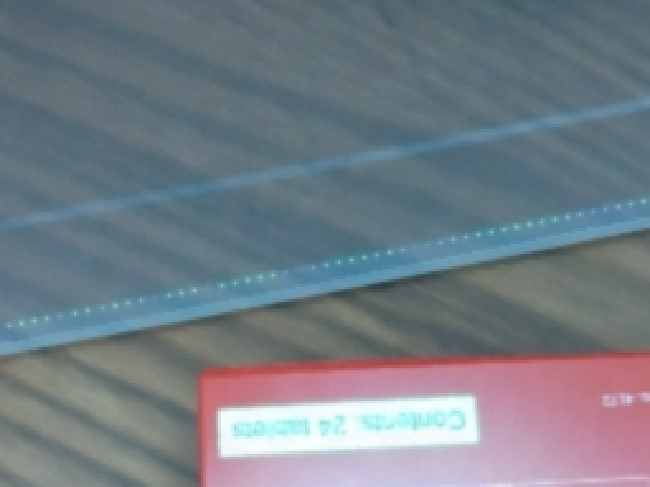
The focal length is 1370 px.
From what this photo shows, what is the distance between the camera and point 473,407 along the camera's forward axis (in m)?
0.189

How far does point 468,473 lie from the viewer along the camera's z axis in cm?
18.6

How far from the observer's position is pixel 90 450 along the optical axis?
0.219 meters

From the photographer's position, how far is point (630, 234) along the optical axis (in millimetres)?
233

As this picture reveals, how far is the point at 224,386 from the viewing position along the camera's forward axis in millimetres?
191

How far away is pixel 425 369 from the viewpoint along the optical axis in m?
0.191

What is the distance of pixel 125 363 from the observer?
0.737 ft

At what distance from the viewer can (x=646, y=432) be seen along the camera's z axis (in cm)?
18.8
